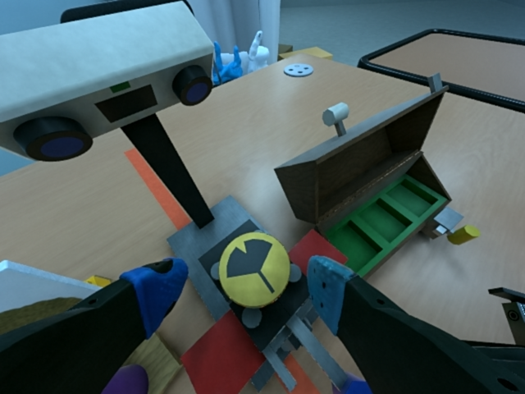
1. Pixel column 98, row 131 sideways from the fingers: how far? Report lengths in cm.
left by 7.8
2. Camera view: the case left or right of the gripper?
right
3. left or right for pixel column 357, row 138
right
